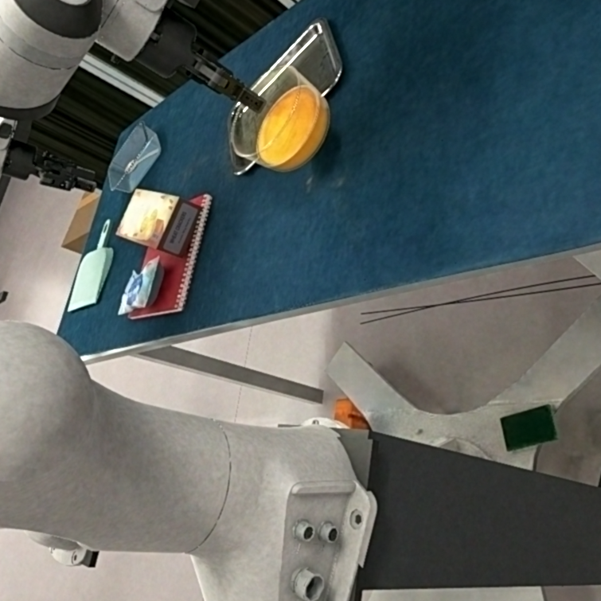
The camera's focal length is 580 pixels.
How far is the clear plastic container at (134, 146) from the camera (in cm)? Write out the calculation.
Real size ≈ 15.7 cm
Opposite edges: (112, 190), (153, 131)
Size in the image = √((153 − 112)² + (190 − 131)²) = 72 px
Depth = focal length × real size ÷ size in the image = 580 × 15.7 ÷ 72 = 126.5 cm
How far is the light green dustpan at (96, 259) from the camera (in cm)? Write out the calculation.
Real size ≈ 20.3 cm
Opposite edges: (78, 307), (112, 220)
Size in the image = √((112 − 78)² + (307 − 220)²) = 93 px
Depth = focal length × real size ÷ size in the image = 580 × 20.3 ÷ 93 = 126.6 cm
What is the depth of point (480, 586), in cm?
66.2
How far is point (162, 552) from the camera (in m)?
0.457
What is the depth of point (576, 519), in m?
0.861
